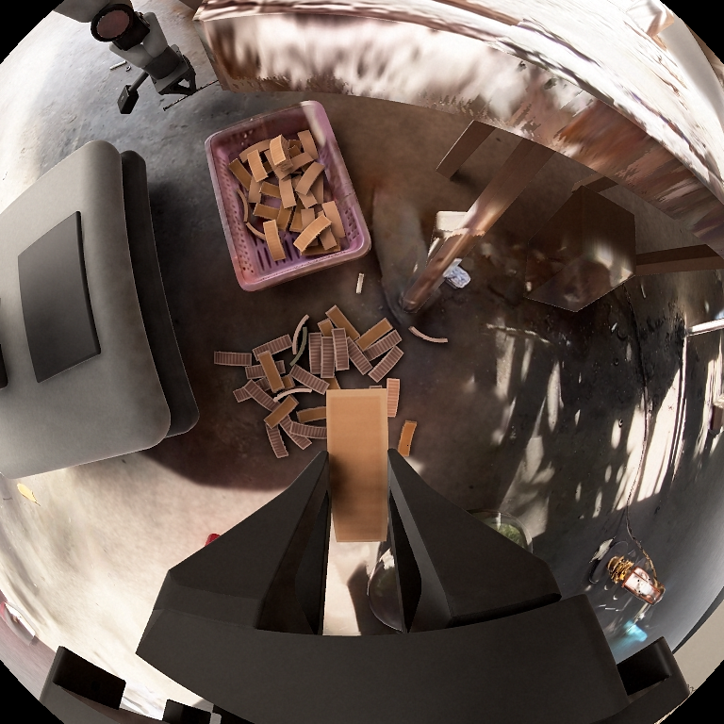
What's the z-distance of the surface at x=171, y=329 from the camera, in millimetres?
434 millimetres
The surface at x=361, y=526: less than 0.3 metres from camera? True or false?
True
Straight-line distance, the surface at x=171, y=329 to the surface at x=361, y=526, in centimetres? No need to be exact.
45 centimetres
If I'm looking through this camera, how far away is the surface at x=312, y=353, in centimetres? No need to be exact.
51 centimetres
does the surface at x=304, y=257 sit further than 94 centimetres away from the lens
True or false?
False
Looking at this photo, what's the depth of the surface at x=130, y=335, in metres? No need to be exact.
0.33 metres
